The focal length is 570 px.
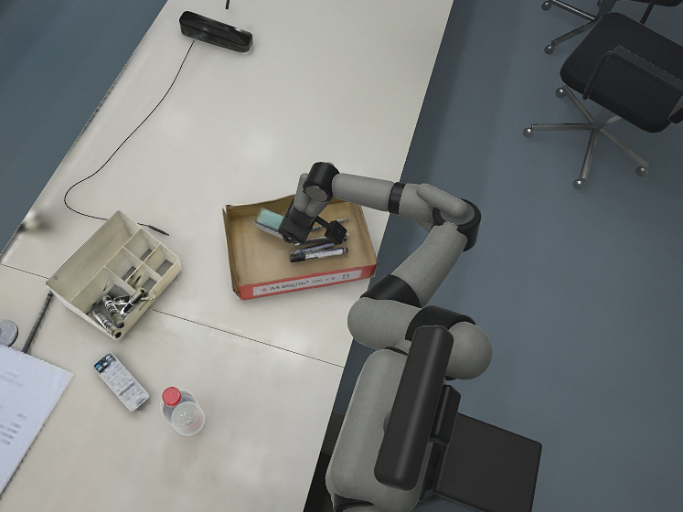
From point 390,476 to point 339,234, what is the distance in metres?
0.77

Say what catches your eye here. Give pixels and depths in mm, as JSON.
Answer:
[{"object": "clear water bottle", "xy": [187, 410], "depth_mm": 1033}, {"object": "long black block", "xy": [210, 35], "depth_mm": 1651}]

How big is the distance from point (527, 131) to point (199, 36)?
156.0cm

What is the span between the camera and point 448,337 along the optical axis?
632 mm

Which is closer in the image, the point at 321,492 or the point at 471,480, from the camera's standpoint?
the point at 471,480

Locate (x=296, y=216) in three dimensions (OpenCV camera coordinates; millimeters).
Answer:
(-98, -87, 1238)

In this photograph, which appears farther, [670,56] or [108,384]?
[670,56]

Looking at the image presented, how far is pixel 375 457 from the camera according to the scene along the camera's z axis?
69.9 centimetres

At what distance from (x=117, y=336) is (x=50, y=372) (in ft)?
0.57

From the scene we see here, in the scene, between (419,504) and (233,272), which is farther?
(233,272)

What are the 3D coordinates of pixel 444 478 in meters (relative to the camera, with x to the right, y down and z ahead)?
(0.133, 0.287, 0.732)

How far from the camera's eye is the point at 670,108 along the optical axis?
2130 millimetres

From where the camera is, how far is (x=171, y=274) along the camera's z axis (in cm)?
130.5

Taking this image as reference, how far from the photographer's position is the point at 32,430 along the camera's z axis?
1149mm

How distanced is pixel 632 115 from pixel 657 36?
45.7cm

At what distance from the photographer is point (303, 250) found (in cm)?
138.2

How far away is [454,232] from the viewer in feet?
3.29

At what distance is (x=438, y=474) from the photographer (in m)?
0.74
